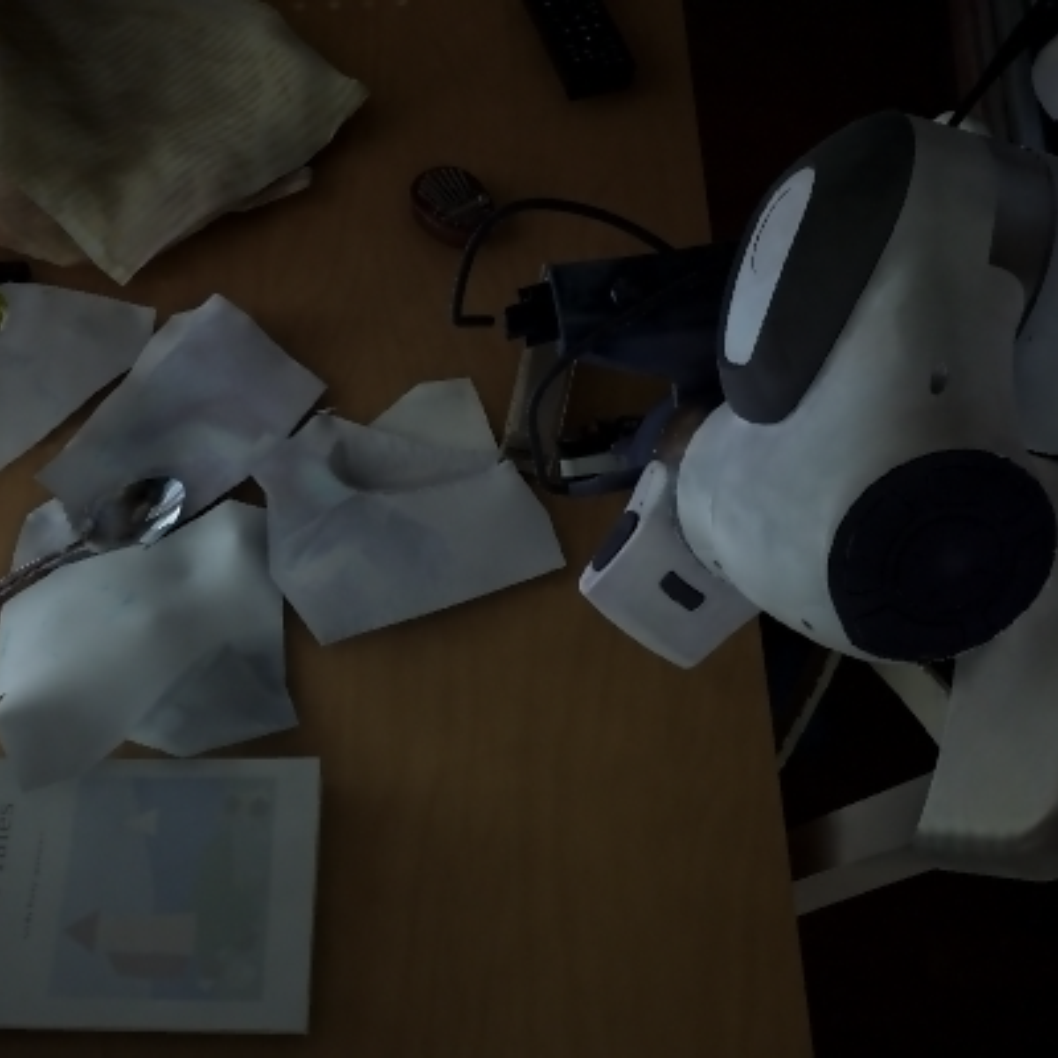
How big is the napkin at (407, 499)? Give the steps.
Actual size ≈ 15.7 cm
Endpoints: (269, 546), (512, 465)
Size in pixels = √((512 − 269)² + (546 − 465)²) = 256 px
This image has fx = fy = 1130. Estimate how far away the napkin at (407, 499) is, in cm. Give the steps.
Distance from the camera = focal length × actual size ÷ size in pixels = 1130 × 15.7 ÷ 256 = 69.3 cm
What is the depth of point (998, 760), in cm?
50.7
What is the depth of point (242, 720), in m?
0.60
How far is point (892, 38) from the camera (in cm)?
202.8
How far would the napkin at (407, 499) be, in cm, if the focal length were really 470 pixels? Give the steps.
Distance from the camera = focal length × actual size ÷ size in pixels = 470 × 15.7 ÷ 256 = 28.8 cm
